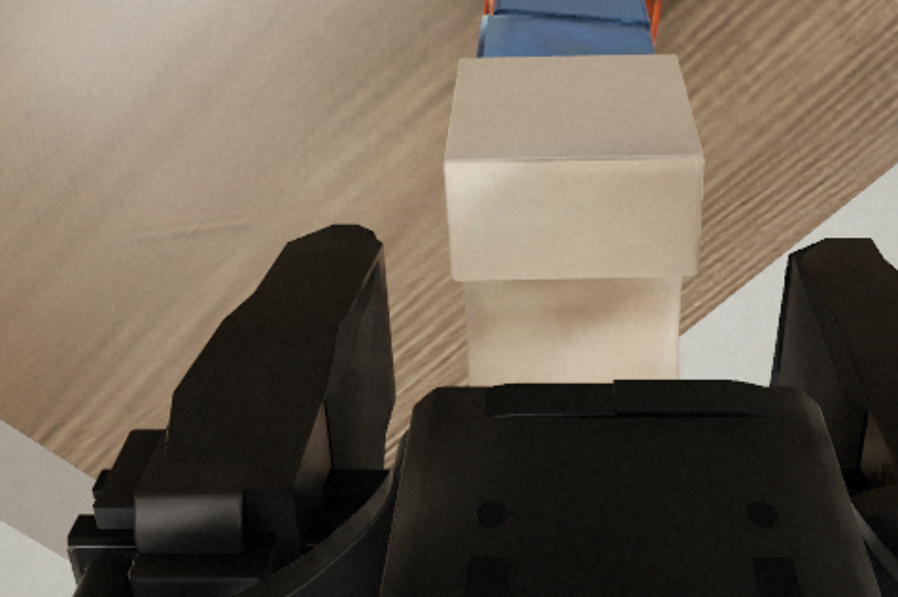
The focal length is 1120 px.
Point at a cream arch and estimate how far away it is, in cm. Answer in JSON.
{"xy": [583, 233], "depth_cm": 12.5}
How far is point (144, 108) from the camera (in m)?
0.287
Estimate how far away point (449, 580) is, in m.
0.063
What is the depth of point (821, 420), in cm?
7.7
